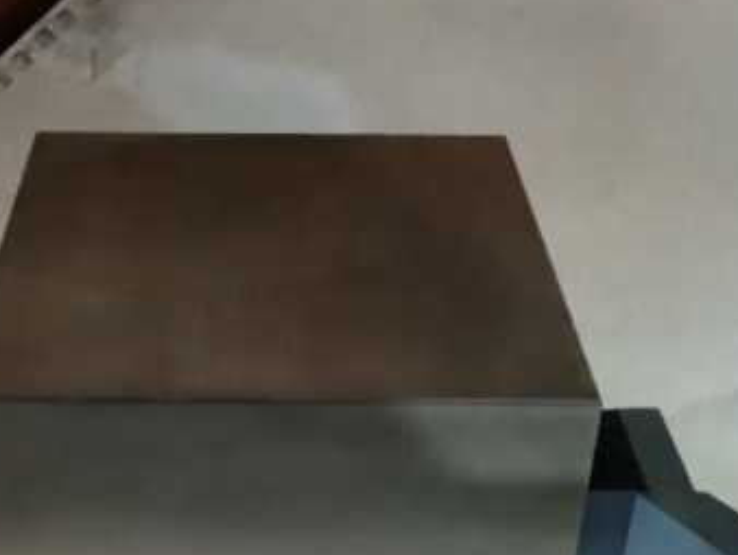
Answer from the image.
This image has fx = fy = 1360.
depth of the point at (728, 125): 0.263 metres
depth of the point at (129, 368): 0.128 metres
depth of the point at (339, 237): 0.152 metres
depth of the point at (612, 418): 0.157 metres
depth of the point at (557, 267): 0.277 metres
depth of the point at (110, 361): 0.128 metres
